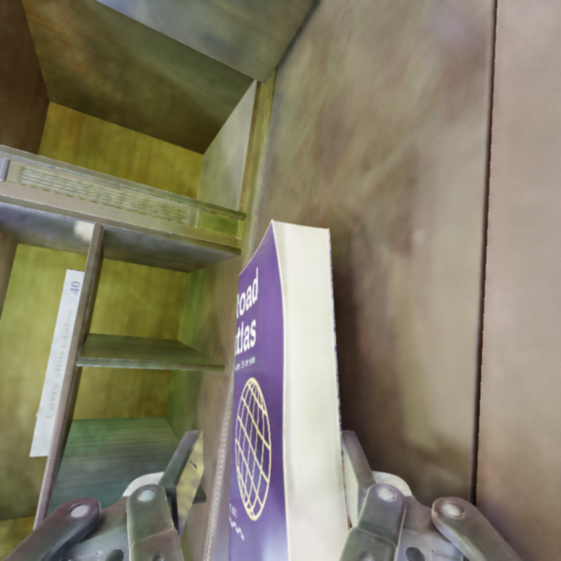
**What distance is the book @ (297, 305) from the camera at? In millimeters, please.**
That's 154 millimeters.

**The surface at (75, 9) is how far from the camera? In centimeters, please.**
The depth is 31.2 centimeters.

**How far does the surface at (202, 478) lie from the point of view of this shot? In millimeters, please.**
It's about 324 millimeters away.

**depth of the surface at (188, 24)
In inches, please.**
It's 11.7 inches away.

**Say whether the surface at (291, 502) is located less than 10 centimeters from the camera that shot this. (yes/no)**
no

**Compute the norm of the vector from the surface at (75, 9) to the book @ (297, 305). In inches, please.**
I'd say 14.7 inches.

